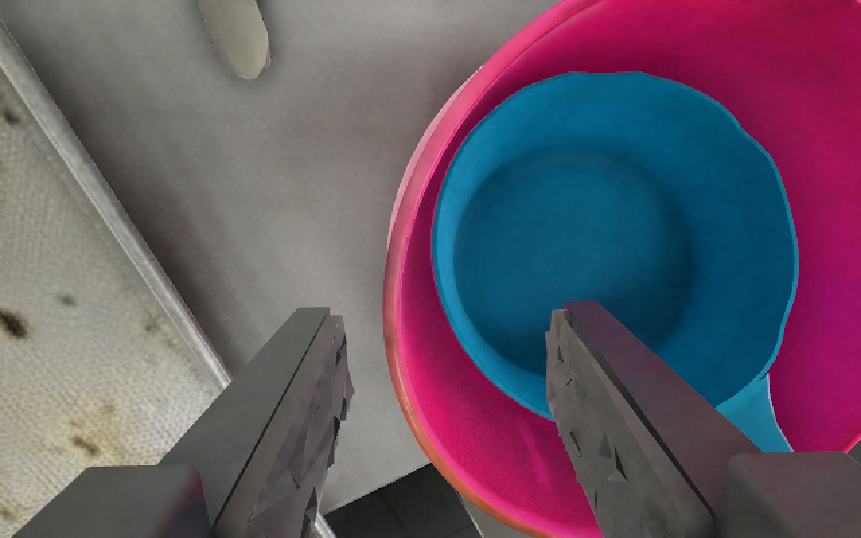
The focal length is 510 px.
Pixel (74, 18) — how far ahead of the fingertips along the approach axis?
a. 9 cm
b. 18 cm
Answer:
a.
Move the jaws to point at pixel (74, 18): how far each way?
a. 10 cm left, then 6 cm up
b. 10 cm left, then 6 cm down
c. 10 cm right, then 6 cm up
d. 10 cm right, then 6 cm down
Answer:
a.
My camera shows pixel (795, 147); should I move up or down in this frame to point straight at it?
a. up
b. down
Answer:
a.
How big is the gap between the gripper tips and pixel (121, 311)?
a. 7 cm
b. 2 cm
c. 13 cm
d. 4 cm
Answer:
c.
Sideways move to line up with pixel (795, 147), please.
a. 9 cm right
b. 9 cm left
Answer:
a.
How far ahead of your fingertips is pixel (795, 147), counting only the way the gripper faces?
a. 7 cm
b. 3 cm
Answer:
a.
